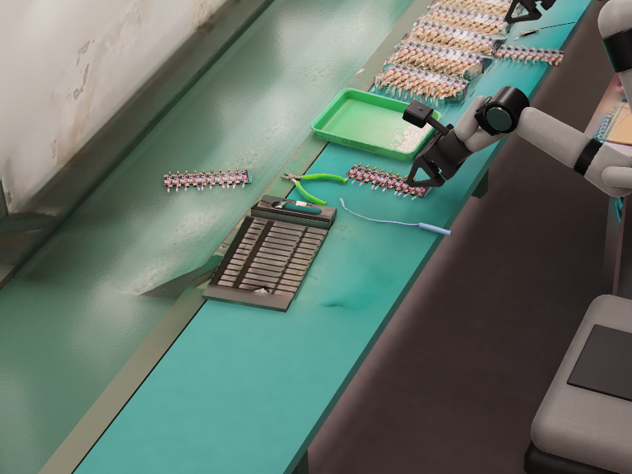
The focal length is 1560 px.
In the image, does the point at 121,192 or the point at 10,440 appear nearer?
the point at 10,440

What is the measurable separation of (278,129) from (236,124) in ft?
0.282

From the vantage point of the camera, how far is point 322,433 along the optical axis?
133.11 inches

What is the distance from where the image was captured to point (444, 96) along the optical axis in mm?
3060

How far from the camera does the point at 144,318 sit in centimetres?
260.8

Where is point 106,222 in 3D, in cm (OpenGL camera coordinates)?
(-37.9, 2.6, -282.8)

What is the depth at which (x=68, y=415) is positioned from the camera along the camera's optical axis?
2.429 m

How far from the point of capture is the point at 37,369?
8.260ft

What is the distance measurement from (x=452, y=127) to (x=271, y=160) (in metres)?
0.376

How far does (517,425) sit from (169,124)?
1.005 m

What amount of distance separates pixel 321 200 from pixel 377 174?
134 mm

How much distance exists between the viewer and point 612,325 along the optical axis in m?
3.320

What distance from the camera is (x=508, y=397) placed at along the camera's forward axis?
3.447 metres

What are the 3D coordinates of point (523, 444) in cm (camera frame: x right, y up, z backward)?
(44.5, -44.5, -332.9)

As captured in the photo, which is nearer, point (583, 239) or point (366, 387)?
point (366, 387)

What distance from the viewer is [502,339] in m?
3.604

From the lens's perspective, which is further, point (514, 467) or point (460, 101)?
point (514, 467)
